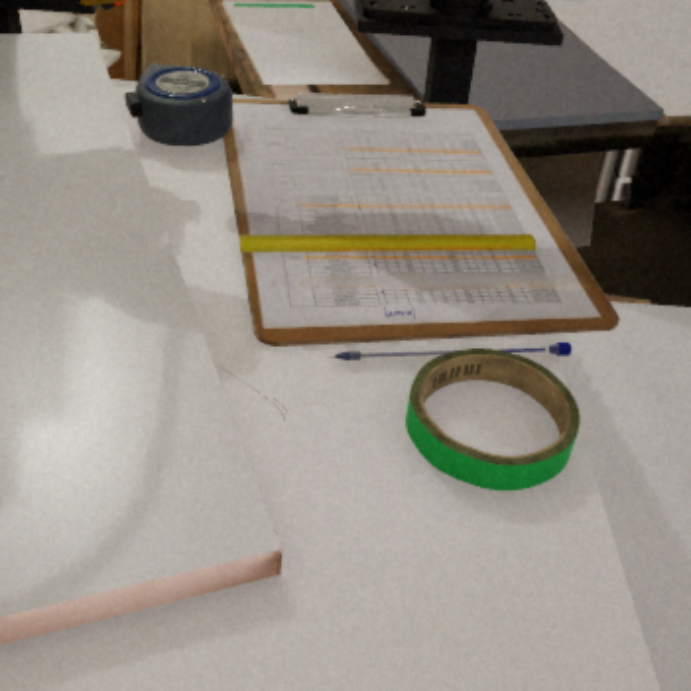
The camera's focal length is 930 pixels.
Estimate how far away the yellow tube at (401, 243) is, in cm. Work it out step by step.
Actual span ≈ 19.9 cm
Edge pixels: (240, 243), (535, 243)
Span in pixels = 535 − 240 = 295 px
Distance from the camera = focal length × actual span / span in pixels = 930 × 19.9 / 295 = 62.7 cm
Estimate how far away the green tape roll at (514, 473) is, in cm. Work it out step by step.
Actual span ≈ 8.8 cm
Edge pixels: (409, 391), (572, 445)
Span in pixels = √((572 − 409)² + (445 − 391)²) = 172 px
Distance from the camera = focal length × actual span / span in pixels = 930 × 8.8 / 172 = 47.6 cm
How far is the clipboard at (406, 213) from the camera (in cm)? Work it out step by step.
Actual span ≈ 22.9 cm
Edge pixels: (236, 222), (548, 207)
Span in pixels = √((548 − 236)² + (222 − 207)²) = 312 px
Distance from the camera = focal length × actual span / span in pixels = 930 × 22.9 / 312 = 68.3 cm
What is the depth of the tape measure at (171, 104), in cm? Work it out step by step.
Actual span ≈ 7.5 cm
Edge pixels: (126, 104), (232, 104)
Span in pixels = 232 − 126 = 106 px
Distance from the camera = focal length × actual span / span in pixels = 930 × 7.5 / 106 = 65.8 cm
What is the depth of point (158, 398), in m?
0.456
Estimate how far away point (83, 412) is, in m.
0.442
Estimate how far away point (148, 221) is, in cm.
57.9
